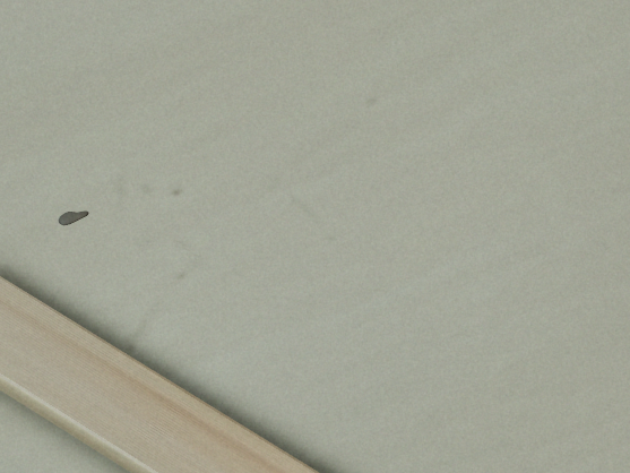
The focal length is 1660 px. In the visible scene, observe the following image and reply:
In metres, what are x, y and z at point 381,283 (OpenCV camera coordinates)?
(0.013, 0.009, 0.321)

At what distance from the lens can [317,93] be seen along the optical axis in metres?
0.343

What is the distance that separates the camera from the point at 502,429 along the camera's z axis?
30.7 cm

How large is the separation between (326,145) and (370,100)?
0.015 meters

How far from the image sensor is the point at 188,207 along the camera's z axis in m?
0.326

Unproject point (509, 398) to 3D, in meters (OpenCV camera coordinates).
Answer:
(0.037, 0.031, 0.311)

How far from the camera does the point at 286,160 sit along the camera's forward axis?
334 millimetres

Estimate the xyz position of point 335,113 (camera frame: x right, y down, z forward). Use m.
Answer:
(0.004, -0.025, 0.341)

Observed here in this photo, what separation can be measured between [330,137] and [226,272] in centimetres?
3.9

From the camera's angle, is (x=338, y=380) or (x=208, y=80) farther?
(x=208, y=80)

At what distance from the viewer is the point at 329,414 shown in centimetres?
30.6

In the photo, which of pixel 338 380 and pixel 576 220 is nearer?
pixel 338 380

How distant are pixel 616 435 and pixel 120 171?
10.9cm

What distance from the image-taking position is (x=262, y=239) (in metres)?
0.324

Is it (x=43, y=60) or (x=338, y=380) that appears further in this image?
(x=43, y=60)

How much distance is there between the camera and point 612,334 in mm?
320

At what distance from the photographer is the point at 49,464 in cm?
29.6

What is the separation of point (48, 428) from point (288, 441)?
44 mm

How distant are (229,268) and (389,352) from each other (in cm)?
3.5

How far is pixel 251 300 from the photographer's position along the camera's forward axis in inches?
12.47

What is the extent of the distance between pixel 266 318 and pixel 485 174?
0.186ft
